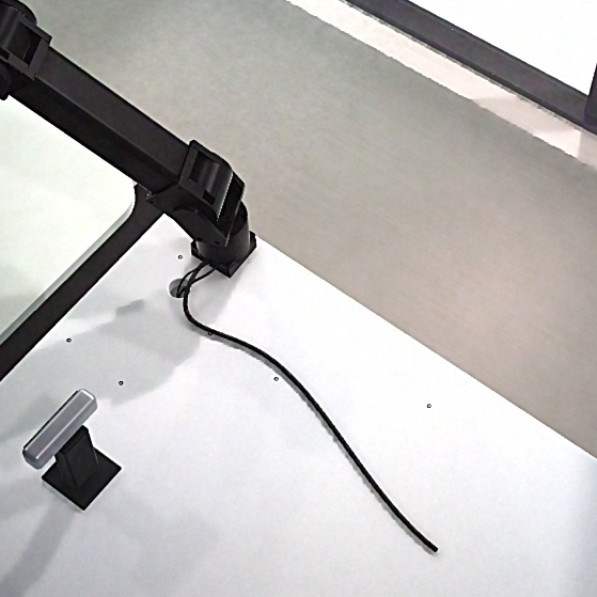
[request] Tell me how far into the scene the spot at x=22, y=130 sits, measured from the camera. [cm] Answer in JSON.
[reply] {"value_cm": 181}
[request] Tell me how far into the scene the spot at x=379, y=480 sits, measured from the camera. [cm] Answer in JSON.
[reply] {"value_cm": 151}
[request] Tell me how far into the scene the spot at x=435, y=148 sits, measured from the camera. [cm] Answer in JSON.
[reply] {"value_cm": 264}
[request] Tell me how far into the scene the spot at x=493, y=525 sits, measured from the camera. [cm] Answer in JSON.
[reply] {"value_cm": 148}
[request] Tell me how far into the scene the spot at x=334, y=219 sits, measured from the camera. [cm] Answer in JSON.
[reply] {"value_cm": 257}
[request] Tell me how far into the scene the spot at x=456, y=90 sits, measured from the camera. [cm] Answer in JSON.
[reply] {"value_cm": 271}
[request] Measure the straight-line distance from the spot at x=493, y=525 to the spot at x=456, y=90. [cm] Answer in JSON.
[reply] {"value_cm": 138}
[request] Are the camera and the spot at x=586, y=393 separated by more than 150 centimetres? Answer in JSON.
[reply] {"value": true}
